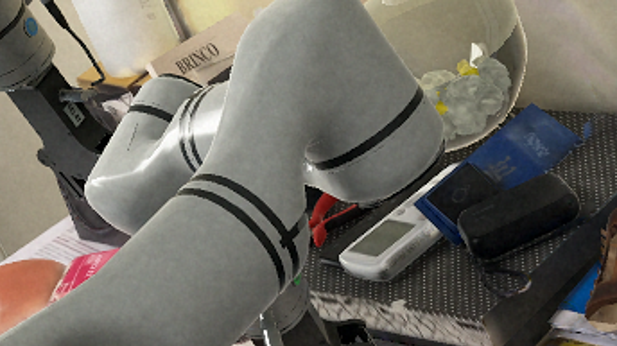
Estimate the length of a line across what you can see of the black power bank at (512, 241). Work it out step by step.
True size ~ 8.6 cm
Edge pixels: (472, 260), (579, 211)
Size in pixels = sqrt((579 - 472)**2 + (260 - 211)**2) = 118 px
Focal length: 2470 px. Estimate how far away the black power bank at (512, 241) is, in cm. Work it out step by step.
Depth = focal length * true size / size in pixels = 2470 * 8.6 / 118 = 180.0 cm
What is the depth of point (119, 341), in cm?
113.9
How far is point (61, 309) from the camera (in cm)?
112.8
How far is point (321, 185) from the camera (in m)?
1.267
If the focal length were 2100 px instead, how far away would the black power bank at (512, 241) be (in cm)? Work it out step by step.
Depth = focal length * true size / size in pixels = 2100 * 8.6 / 118 = 153.1 cm
